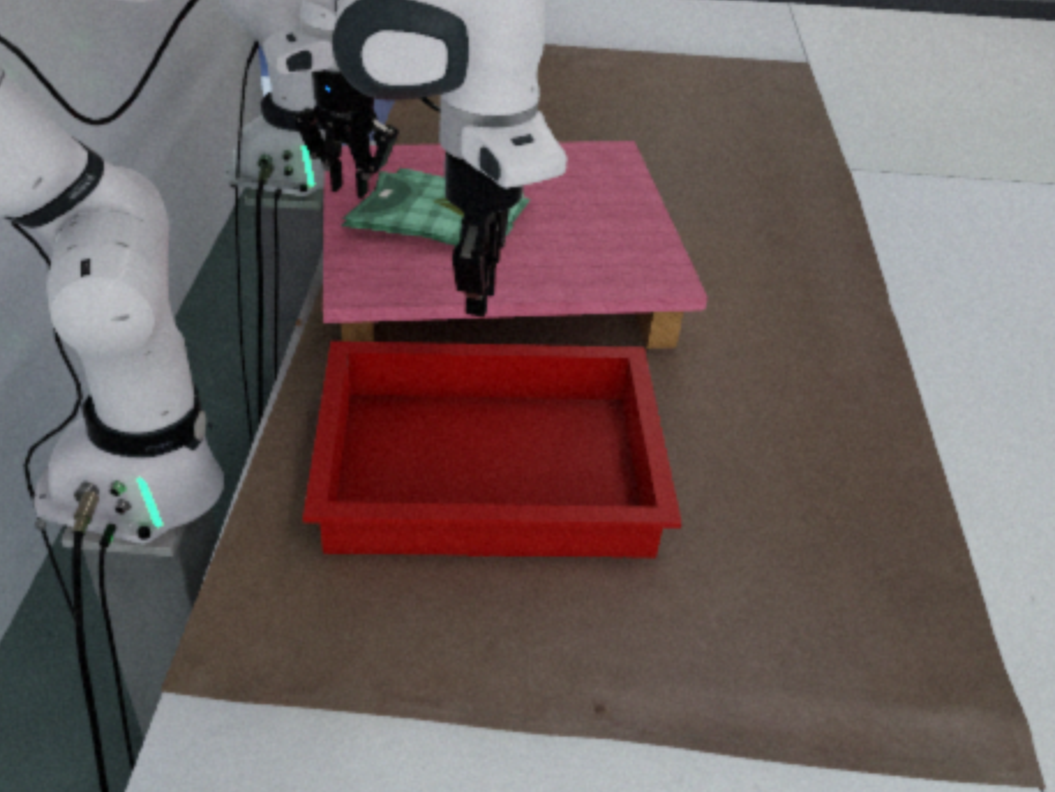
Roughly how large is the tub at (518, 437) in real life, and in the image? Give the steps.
Physical span ≈ 38.2 cm
Opposite edges: (314, 447), (667, 452)
Span in pixels = √((667 − 314)² + (452 − 447)²) = 353 px
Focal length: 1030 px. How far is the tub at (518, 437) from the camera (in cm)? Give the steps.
Depth = focal length × physical span ÷ span in pixels = 1030 × 38.2 ÷ 353 = 111.5 cm
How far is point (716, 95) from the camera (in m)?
1.979
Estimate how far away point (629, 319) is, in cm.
142.1
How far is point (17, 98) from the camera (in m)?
0.929
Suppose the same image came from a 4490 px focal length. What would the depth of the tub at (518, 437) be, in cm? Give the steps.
Depth = focal length × physical span ÷ span in pixels = 4490 × 38.2 ÷ 353 = 485.9 cm
